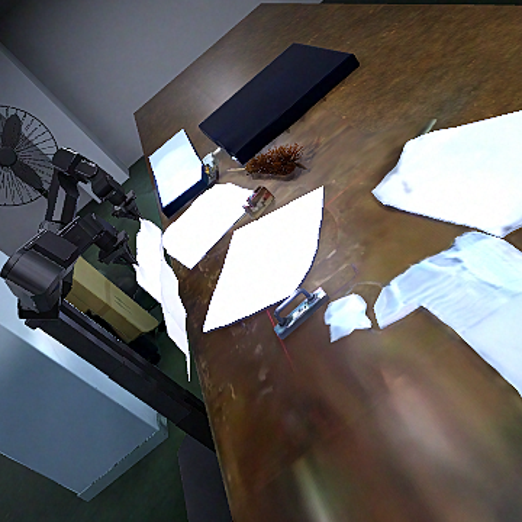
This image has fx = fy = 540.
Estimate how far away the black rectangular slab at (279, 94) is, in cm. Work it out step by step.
True span ≈ 81.7 cm
Edge pixels: (220, 146), (332, 49)
Apparent span = √((332 - 220)² + (146 - 49)²) = 148 px
Distance = focal length × true span / apparent span = 540 × 81.7 / 148 = 298.1 cm
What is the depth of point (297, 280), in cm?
175.4
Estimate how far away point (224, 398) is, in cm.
158.7
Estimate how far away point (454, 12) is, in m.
2.520
